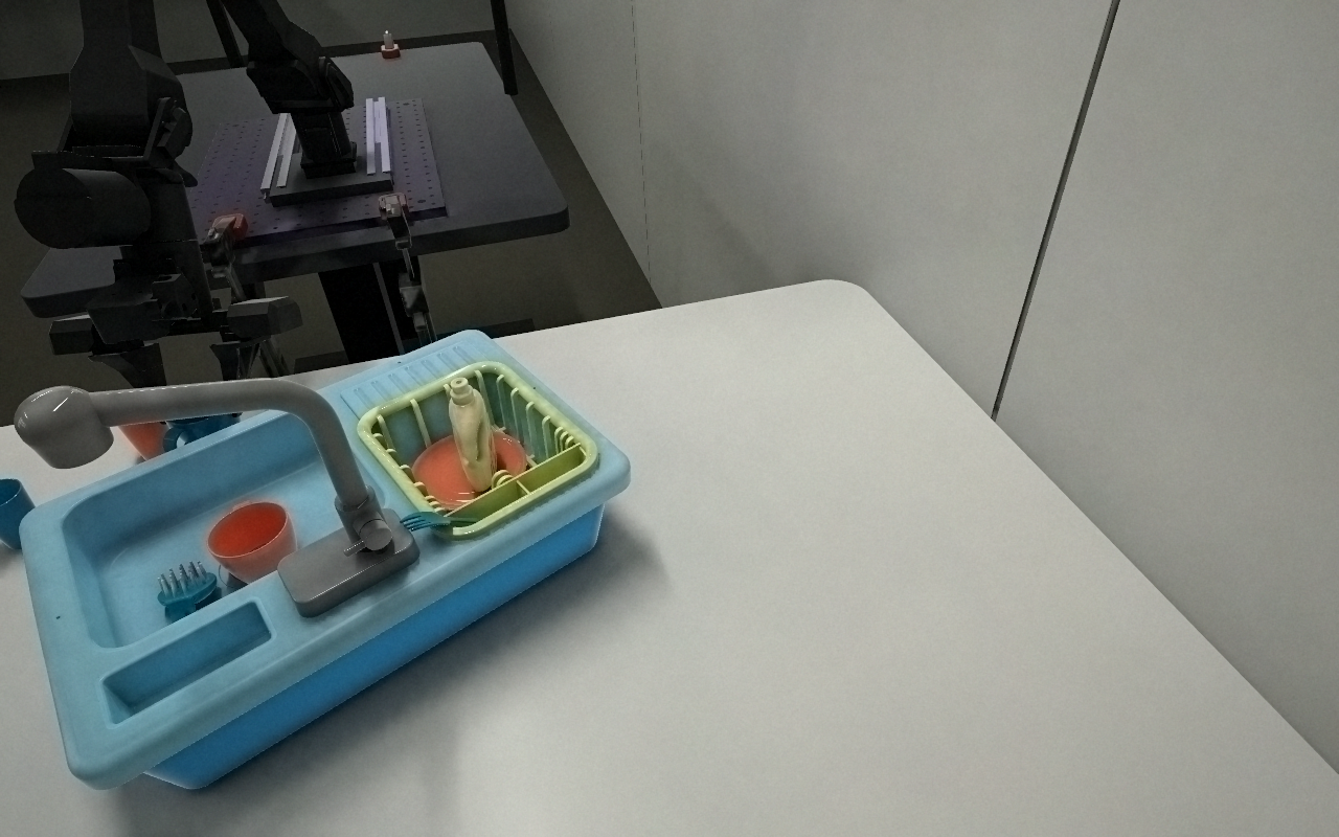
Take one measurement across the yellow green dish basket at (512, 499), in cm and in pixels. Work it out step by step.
Physical size ≈ 14.0 cm
Opposite edges: (398, 488), (549, 402)
Apparent size = √((549 − 398)² + (488 − 402)²) = 174 px
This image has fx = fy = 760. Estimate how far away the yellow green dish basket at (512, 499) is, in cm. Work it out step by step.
Depth = focal length × physical size / apparent size = 760 × 14.0 / 174 = 61.1 cm
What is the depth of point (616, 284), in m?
2.32
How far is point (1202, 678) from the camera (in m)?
0.55
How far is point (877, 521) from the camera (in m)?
0.67
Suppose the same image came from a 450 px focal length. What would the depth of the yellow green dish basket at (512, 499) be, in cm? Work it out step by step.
Depth = focal length × physical size / apparent size = 450 × 14.0 / 174 = 36.2 cm
